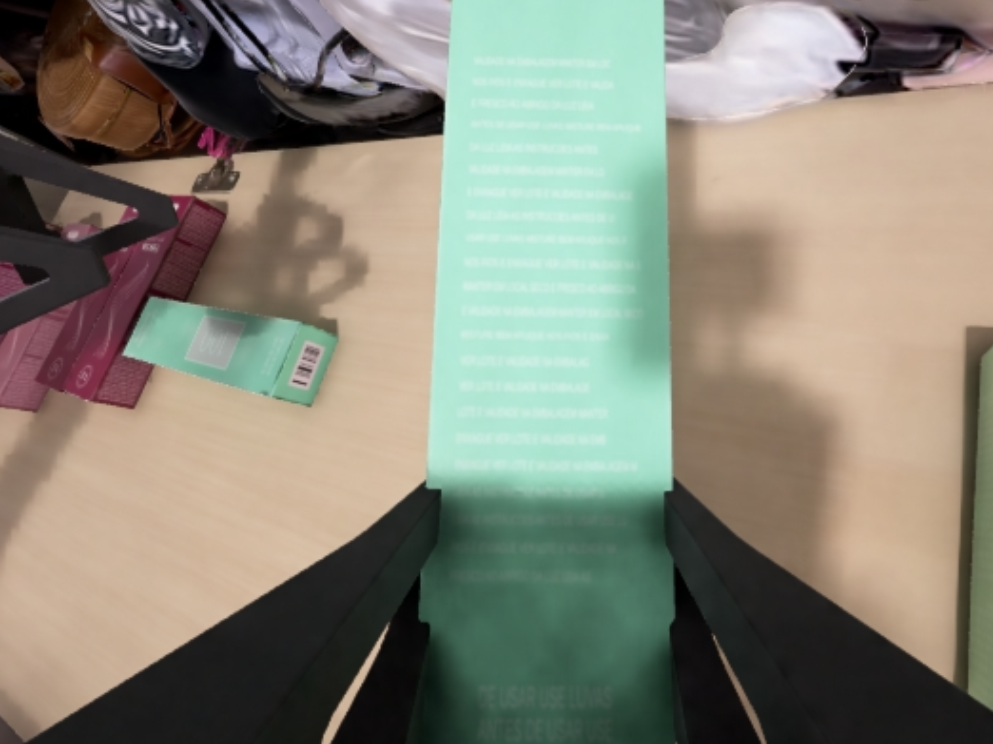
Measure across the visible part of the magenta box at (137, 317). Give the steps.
True size ≈ 17.1 cm
Opposite edges: (95, 403), (198, 198)
Apparent size = √((198 - 95)² + (403 - 198)²) = 229 px
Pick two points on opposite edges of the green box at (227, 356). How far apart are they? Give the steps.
True size ≈ 4.7 cm
Opposite edges: (220, 382), (240, 312)
Apparent size = √((240 - 220)² + (382 - 312)²) = 73 px
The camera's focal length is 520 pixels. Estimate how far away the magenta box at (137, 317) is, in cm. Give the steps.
Depth = focal length × true size / apparent size = 520 × 17.1 / 229 = 38.8 cm
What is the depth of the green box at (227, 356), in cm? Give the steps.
Depth = focal length × true size / apparent size = 520 × 4.7 / 73 = 33.5 cm
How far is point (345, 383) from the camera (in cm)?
32.2
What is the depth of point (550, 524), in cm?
9.6
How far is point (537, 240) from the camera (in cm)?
10.4
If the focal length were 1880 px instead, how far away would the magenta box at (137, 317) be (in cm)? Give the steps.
Depth = focal length × true size / apparent size = 1880 × 17.1 / 229 = 140.4 cm
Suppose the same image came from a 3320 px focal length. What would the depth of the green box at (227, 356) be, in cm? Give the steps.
Depth = focal length × true size / apparent size = 3320 × 4.7 / 73 = 213.8 cm
